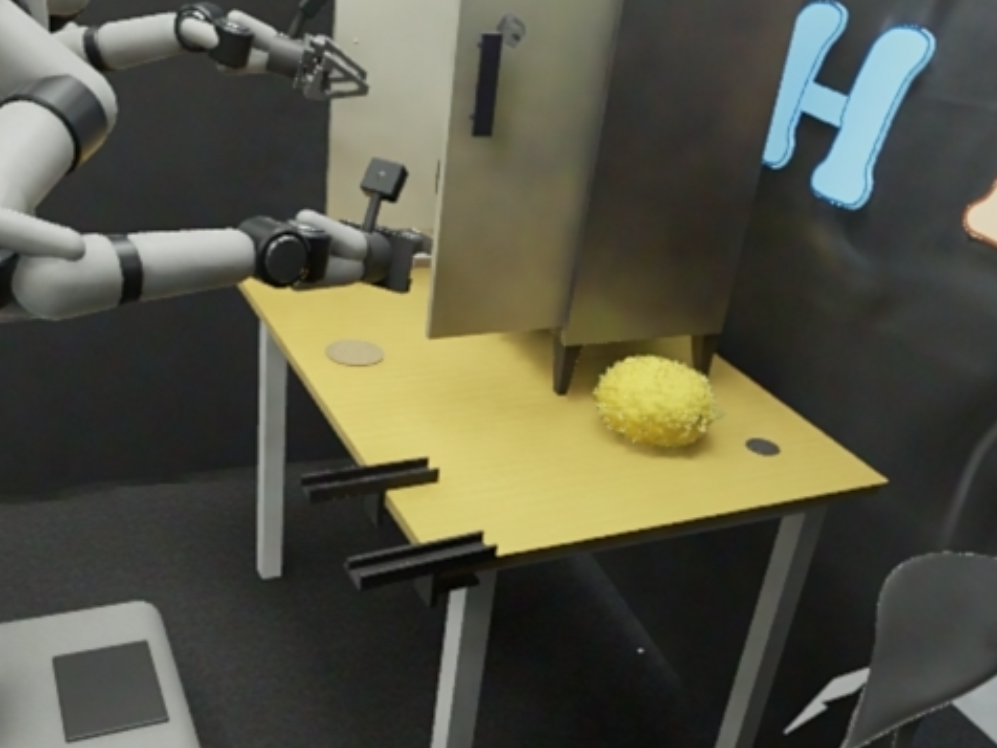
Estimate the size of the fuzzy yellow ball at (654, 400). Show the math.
True span ≈ 17.8 cm
Endpoints: (597, 387), (720, 417)
Span in the image = √((720 − 597)² + (417 − 387)²) = 127 px
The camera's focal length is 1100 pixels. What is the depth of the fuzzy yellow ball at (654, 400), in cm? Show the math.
Distance from the camera = focal length × true span / span in the image = 1100 × 17.8 / 127 = 154.2 cm
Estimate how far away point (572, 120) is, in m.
1.451
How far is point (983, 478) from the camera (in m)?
1.581
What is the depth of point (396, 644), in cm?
224.1
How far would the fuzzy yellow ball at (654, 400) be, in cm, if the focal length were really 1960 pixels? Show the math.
Distance from the camera = focal length × true span / span in the image = 1960 × 17.8 / 127 = 274.7 cm
